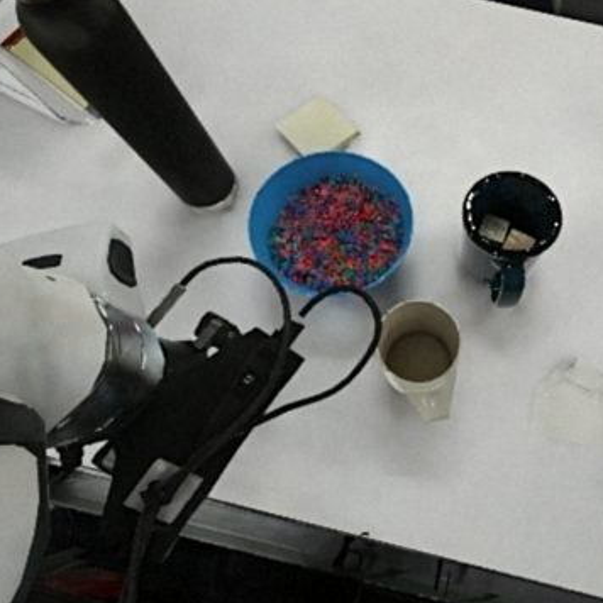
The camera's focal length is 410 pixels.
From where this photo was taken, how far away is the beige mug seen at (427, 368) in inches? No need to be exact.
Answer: 17in
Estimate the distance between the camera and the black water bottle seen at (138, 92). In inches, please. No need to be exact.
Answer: 17in
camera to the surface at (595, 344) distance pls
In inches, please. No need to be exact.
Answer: 15in
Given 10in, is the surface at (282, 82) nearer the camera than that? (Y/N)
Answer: N
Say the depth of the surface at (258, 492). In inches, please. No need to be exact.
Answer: 17in
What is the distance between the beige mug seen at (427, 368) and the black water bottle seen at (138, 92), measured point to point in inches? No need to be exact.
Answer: 14in
